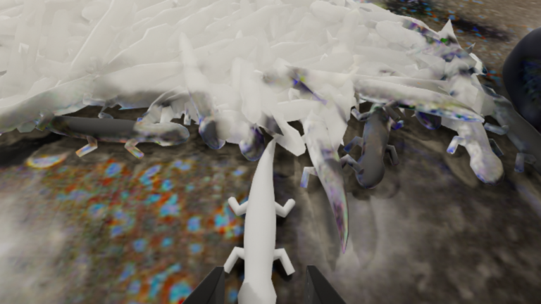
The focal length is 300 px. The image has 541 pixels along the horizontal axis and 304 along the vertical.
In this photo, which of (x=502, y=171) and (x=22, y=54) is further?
(x=22, y=54)

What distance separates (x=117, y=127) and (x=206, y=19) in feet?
0.268

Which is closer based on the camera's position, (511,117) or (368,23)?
(511,117)

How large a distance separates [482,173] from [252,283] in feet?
0.398

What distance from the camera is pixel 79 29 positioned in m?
0.187

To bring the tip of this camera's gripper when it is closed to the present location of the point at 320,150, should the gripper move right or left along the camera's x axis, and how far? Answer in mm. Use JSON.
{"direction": "right", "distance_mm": 26}

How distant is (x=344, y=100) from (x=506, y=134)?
95 mm

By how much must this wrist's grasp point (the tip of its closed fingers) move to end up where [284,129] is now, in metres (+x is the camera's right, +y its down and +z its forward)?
(0.009, -0.057, 0.041)

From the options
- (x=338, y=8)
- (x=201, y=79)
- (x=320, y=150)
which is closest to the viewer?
(x=320, y=150)

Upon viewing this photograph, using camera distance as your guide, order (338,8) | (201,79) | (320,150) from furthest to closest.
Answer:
1. (338,8)
2. (201,79)
3. (320,150)

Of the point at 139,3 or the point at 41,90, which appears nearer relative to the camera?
the point at 41,90

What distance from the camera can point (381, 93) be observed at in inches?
6.34

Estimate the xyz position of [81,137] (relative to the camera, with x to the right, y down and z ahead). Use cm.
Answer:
(-9.8, -0.8, 15.6)

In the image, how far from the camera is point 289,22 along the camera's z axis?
0.193 m

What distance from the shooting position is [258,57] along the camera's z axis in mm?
174

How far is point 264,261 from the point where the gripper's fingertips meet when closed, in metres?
0.008

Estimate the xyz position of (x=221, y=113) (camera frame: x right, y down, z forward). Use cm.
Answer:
(-2.6, -2.0, 15.7)

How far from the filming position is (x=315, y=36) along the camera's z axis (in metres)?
0.189

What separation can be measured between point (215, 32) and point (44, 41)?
106 millimetres

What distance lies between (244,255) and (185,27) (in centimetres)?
13.5

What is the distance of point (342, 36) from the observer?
182mm

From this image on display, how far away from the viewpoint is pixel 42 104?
149mm

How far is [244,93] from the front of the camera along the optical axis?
0.505ft

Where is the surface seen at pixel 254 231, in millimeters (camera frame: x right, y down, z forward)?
(-6, 32, 120)

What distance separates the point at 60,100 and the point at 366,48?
0.173m

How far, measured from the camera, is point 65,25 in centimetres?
19.0
